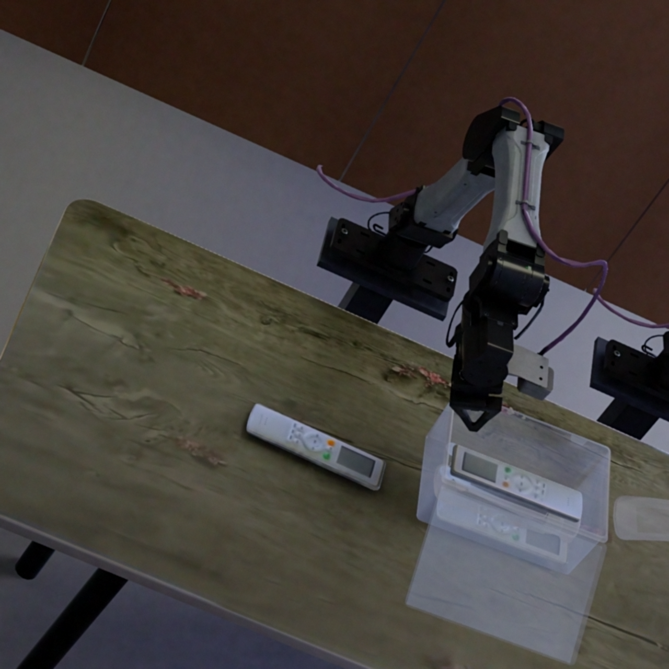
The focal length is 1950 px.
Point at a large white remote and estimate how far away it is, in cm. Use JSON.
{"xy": [489, 473], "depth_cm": 267.4}
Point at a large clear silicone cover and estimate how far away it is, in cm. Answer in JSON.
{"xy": [632, 528], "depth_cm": 261.5}
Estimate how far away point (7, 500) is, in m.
2.410
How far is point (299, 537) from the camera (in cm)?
256.0
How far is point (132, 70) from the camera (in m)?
4.109
